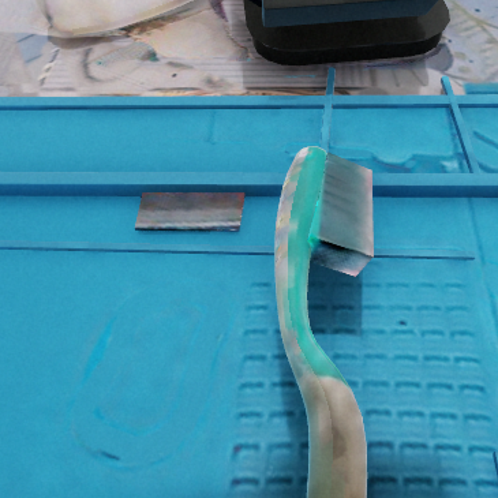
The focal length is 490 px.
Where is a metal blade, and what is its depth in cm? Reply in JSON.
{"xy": [198, 206], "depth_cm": 15.5}
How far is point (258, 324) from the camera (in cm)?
13.4
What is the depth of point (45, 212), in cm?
15.6
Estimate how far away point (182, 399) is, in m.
0.123
